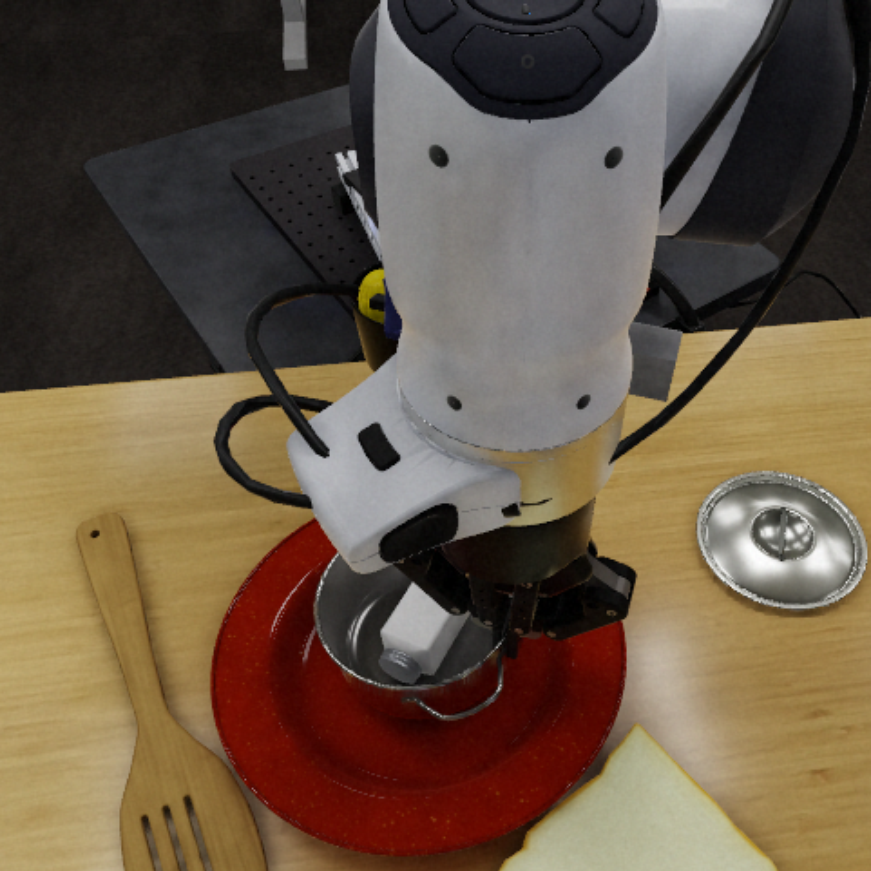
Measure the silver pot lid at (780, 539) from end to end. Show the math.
Real span ≈ 12.1 cm
Opposite edges: (703, 501), (859, 579)
Apparent span = √((859 - 703)² + (579 - 501)²) = 174 px
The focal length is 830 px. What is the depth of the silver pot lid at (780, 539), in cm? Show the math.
Distance = focal length · real span / apparent span = 830 · 12.1 / 174 = 57.7 cm
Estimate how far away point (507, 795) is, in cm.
46.6
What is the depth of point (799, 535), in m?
0.604
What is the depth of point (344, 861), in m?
0.468
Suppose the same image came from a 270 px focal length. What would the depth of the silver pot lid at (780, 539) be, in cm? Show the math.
Distance = focal length · real span / apparent span = 270 · 12.1 / 174 = 18.8 cm
